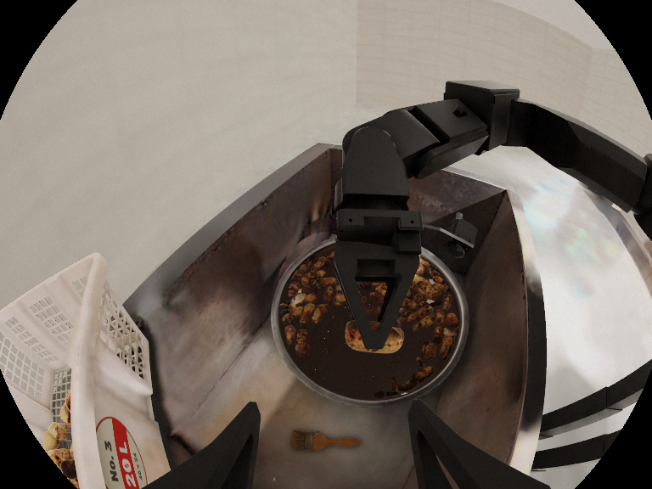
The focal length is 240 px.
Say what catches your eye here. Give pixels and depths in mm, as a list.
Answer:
- white plastic basket [113,403]: 134 mm
- wooden handled brush [312,443]: 460 mm
- blotchy elongated food [354,341]: 180 mm

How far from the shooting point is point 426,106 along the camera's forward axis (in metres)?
0.241

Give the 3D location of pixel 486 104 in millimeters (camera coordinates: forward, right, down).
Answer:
(234, 217, -188)

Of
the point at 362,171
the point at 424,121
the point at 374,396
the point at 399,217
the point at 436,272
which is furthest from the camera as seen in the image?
the point at 436,272

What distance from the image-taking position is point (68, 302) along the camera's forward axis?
0.612 ft

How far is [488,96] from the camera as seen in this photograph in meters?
0.224

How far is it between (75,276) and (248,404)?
0.311 m

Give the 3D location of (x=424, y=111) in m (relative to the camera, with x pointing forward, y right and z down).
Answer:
(0.235, 0.115, -0.155)

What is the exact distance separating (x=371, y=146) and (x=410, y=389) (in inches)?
20.16

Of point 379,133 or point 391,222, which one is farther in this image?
point 379,133

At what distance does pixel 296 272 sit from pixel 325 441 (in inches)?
19.21

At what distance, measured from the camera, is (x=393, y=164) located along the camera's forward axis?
196mm

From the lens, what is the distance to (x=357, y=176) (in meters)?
0.194

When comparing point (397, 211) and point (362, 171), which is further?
point (362, 171)

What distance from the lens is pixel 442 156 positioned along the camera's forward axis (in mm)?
227

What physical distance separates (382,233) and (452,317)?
0.514 m

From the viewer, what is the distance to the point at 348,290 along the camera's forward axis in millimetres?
180

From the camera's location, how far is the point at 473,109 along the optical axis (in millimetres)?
258
